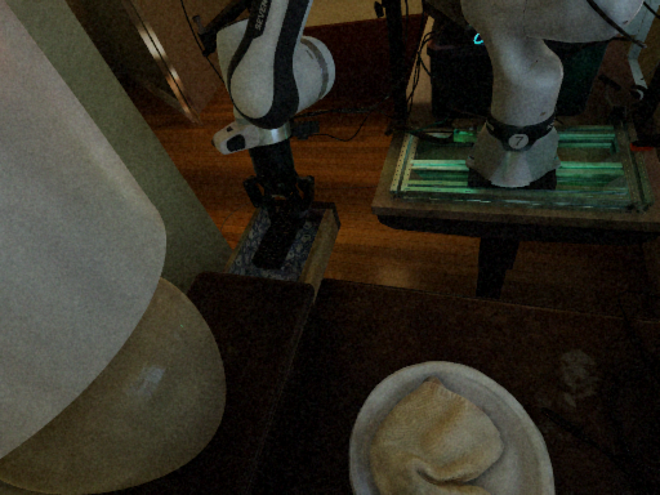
> Could you estimate how far the cream cloth @ (451, 449) is from the camera (mm)?
487 mm from the camera.
> Compute the norm of the vector from the surface at (486, 396) to the cream cloth @ (451, 449). Use mm.
About 97 mm apart.
> So how far away from us is the surface at (440, 454) in this picture (mm)?
Depth: 482 mm.
> The surface at (110, 387) or the surface at (486, 396), which one's closer?
The surface at (110, 387) is closest.
> Give me the range from the camera to the surface at (561, 43). Use mm.
I'd estimate 814 mm.
> depth of the surface at (404, 120)
Use mm.
1050 mm or so.
